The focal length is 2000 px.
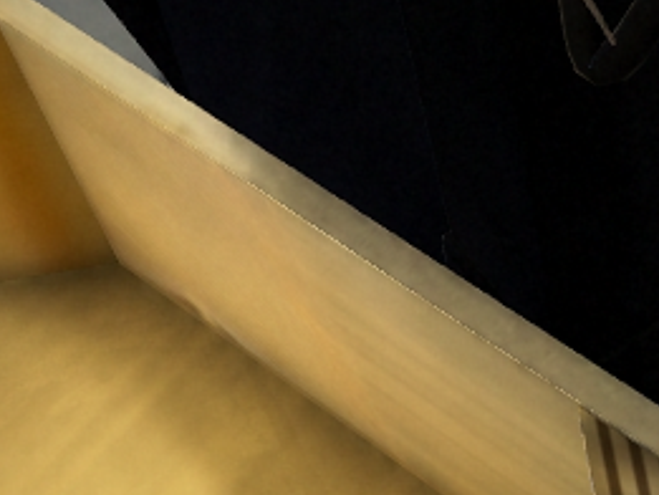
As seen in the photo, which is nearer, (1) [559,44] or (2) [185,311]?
(2) [185,311]

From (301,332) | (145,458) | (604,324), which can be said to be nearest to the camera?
(301,332)

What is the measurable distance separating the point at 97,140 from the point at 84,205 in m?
0.028

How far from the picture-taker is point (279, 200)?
226 mm

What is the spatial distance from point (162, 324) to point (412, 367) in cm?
6.5

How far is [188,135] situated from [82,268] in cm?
7.0

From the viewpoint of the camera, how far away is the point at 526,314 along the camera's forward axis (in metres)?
0.666

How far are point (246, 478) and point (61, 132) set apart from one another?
0.175ft

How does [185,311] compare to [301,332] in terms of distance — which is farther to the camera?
[185,311]

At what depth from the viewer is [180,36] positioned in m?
1.328

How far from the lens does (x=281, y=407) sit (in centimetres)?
27.9

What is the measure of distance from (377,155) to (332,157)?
29 millimetres

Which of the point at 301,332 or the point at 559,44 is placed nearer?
the point at 301,332

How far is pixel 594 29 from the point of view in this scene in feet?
0.912

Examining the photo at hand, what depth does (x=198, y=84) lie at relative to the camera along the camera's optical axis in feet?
4.272

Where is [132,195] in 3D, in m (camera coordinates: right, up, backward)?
(-0.026, 0.007, -0.266)

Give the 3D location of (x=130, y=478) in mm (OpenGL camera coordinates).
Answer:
(-28, -32, -277)

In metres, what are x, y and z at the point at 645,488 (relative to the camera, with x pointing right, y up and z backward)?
(0.032, -0.024, -0.199)

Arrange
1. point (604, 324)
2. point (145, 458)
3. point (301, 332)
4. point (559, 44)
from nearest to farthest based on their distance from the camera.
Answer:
1. point (301, 332)
2. point (145, 458)
3. point (559, 44)
4. point (604, 324)

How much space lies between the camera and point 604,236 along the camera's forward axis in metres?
0.615

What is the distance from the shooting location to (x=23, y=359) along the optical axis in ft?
0.957

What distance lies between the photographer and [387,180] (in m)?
1.233

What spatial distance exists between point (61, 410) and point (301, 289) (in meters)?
0.058
